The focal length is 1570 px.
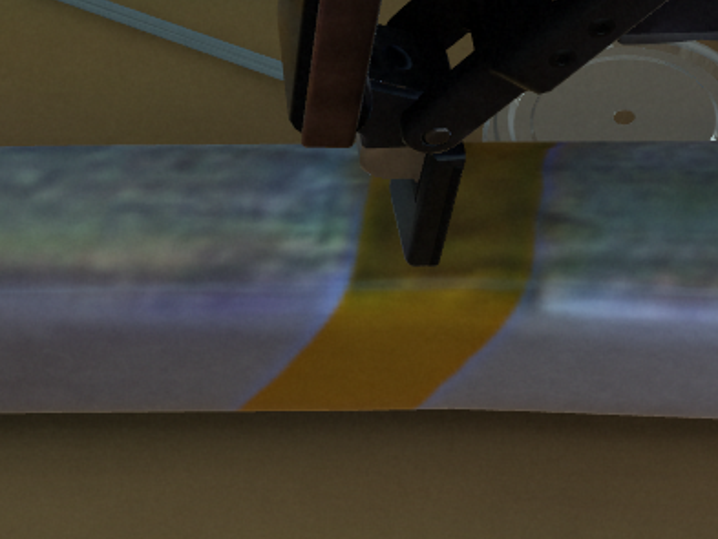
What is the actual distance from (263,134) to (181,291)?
148 mm

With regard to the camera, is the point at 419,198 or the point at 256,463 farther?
the point at 256,463

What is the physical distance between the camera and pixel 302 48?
25.8 cm

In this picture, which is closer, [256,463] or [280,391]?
[280,391]

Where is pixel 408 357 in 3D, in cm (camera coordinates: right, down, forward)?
(1.3, 2.3, 40.6)

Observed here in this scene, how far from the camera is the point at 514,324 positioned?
39.2 cm

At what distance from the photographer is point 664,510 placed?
1.394 ft

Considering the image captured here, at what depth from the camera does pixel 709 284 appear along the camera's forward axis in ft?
1.239

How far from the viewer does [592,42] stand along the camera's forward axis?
260mm

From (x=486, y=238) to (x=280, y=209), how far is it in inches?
2.22

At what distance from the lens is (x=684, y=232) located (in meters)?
0.386

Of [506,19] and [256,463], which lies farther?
[256,463]

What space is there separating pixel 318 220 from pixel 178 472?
94 millimetres

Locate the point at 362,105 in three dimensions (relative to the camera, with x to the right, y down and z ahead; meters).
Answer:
(0.001, -0.028, 0.271)

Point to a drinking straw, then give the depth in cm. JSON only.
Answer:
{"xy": [167, 28], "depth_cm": 57.9}

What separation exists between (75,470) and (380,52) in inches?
8.76

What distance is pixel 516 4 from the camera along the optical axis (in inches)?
10.54

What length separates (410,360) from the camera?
0.408 m
